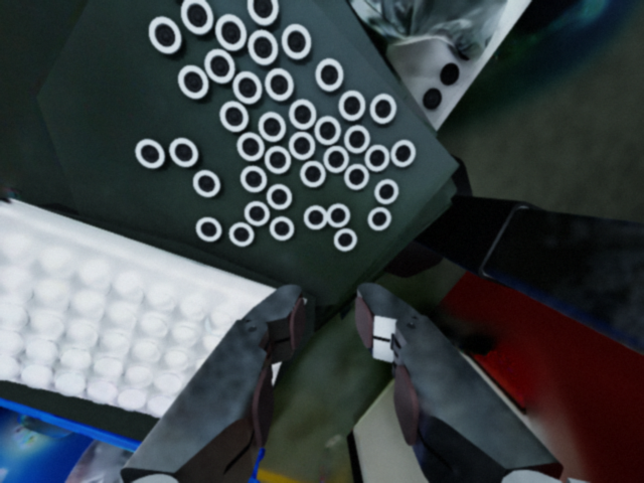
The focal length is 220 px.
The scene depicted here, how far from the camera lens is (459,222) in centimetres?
46.7

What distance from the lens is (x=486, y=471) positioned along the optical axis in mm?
70

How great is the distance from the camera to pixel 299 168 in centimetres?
24.2

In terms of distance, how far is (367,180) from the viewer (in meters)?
0.245

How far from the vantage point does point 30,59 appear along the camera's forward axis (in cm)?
21.7

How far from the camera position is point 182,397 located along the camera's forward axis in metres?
0.090

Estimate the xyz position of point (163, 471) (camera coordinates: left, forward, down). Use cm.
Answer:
(4.8, 6.7, 6.9)

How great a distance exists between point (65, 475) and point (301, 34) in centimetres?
96.2

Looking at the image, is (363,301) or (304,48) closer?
(363,301)

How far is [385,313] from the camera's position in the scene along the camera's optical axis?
0.144 meters

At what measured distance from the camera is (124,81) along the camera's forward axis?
0.210 m

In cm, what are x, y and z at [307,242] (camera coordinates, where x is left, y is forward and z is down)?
(1.7, 26.5, 0.1)

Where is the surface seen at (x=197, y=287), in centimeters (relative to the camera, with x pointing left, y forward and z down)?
(12.4, 22.3, 4.6)

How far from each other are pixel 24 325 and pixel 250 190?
23.7 cm

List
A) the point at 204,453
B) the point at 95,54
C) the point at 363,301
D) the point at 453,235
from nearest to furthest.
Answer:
the point at 204,453, the point at 363,301, the point at 95,54, the point at 453,235

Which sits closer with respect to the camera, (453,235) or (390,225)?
(390,225)

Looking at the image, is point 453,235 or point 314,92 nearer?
point 314,92

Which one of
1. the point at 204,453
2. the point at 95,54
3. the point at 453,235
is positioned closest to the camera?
the point at 204,453

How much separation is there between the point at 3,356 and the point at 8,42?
29.7 cm

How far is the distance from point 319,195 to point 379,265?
12.1cm

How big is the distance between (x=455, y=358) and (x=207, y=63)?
29.4 centimetres

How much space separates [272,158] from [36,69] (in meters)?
0.243

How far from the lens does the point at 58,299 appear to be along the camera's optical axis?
20.3cm
